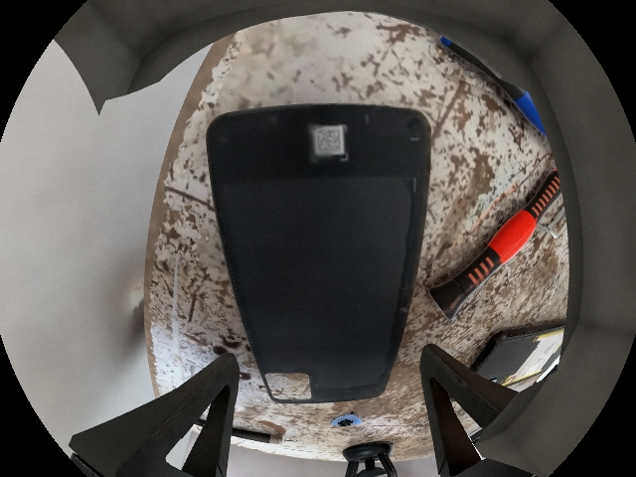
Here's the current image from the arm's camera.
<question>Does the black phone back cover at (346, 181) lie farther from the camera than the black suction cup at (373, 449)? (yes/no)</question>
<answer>No.</answer>
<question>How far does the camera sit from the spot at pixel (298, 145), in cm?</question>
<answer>6.4cm.</answer>
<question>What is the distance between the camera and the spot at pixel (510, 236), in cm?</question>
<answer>6.8cm.</answer>
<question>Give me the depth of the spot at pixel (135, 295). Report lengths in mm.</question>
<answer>629mm.</answer>
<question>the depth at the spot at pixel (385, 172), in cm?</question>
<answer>6.8cm.</answer>
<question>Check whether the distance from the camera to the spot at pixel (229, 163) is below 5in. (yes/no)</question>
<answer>Yes.</answer>
